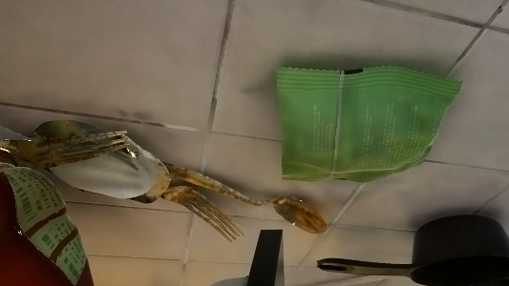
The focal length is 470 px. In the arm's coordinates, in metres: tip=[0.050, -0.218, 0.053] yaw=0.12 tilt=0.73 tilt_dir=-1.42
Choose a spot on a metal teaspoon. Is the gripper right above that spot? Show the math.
Metal teaspoon: at (293, 206)
Where the gripper would land: (374, 48)
Gap right in the image ≈ -0.043 m
Gap up in the image ≈ -0.159 m
Image right, in the arm's axes = (cos(yaw), sin(yaw)) = (cos(0.12), sin(0.12)) = (0.993, 0.120)
Image up, in the arm's axes = (-sin(yaw), cos(yaw)) = (-0.120, 0.993)
Move = gap right · image right + gap up · image up = -0.043 · (0.993, 0.120) + (-0.159) · (-0.120, 0.993) = (-0.024, -0.163) m
New position = tip + move = (0.050, -0.218) + (-0.024, -0.163) = (0.026, -0.381) m
Length of the move = √((-0.024)² + (-0.163)²) = 0.165 m
Lined up (within 0.02 m)? 0.165 ≥ 0.02, so no
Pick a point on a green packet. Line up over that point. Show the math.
Green packet: at (401, 125)
Where the gripper would land: (374, 48)
Gap right in the image ≈ 0.017 m
Gap up in the image ≈ -0.037 m
Image right, in the arm's axes = (cos(yaw), sin(yaw)) = (cos(0.12), sin(0.12)) = (0.993, 0.120)
Image up, in the arm's axes = (-sin(yaw), cos(yaw)) = (-0.120, 0.993)
Move = gap right · image right + gap up · image up = 0.017 · (0.993, 0.120) + (-0.037) · (-0.120, 0.993) = (0.021, -0.035) m
New position = tip + move = (0.050, -0.218) + (0.021, -0.035) = (0.071, -0.253) m
Length of the move = √(0.021² + (-0.035)²) = 0.041 m
Lined up already (within 0.02 m)? 0.041 ≥ 0.02, so no
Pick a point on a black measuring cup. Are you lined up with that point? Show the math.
Black measuring cup: at (463, 248)
Where the gripper would land: (374, 48)
Gap right in the image ≈ 0.085 m
Gap up in the image ≈ -0.179 m
Image right, in the arm's axes = (cos(yaw), sin(yaw)) = (cos(0.12), sin(0.12)) = (0.993, 0.120)
Image up, in the arm's axes = (-sin(yaw), cos(yaw)) = (-0.120, 0.993)
Move = gap right · image right + gap up · image up = 0.085 · (0.993, 0.120) + (-0.179) · (-0.120, 0.993) = (0.106, -0.168) m
New position = tip + move = (0.050, -0.218) + (0.106, -0.168) = (0.156, -0.386) m
Length of the move = √(0.106² + (-0.168)²) = 0.199 m
Lined up (within 0.02 m)? 0.199 ≥ 0.02, so no
